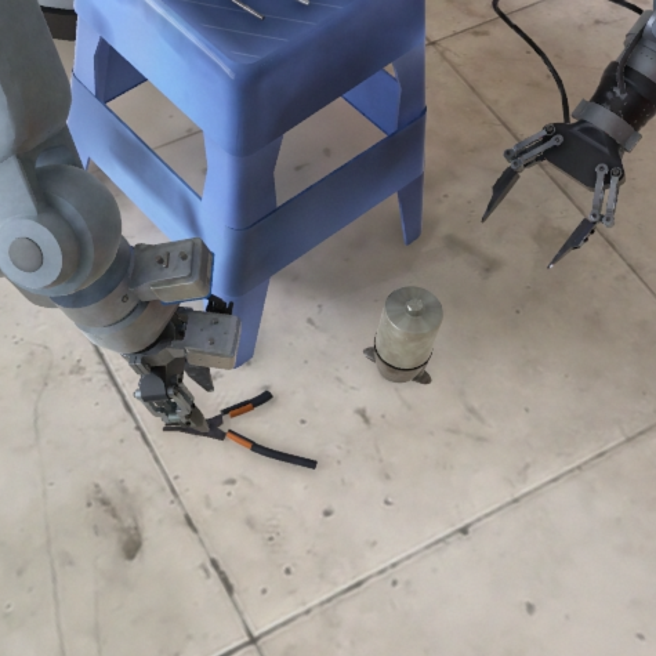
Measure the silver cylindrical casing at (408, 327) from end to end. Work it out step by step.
Physical size ≈ 8.6 cm
Edge pixels: (395, 367), (421, 288)
Size in the image = √((421 - 395)² + (367 - 288)²) = 83 px
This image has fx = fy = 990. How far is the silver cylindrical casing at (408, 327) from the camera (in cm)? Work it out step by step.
Depth = focal length · physical size / size in the image = 990 · 8.6 / 83 = 102.6 cm
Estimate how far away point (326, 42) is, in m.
0.82
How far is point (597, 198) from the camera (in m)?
0.96
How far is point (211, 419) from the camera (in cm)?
101.8
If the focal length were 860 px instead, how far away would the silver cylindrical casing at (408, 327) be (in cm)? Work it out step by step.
Depth = focal length · physical size / size in the image = 860 · 8.6 / 83 = 89.1 cm
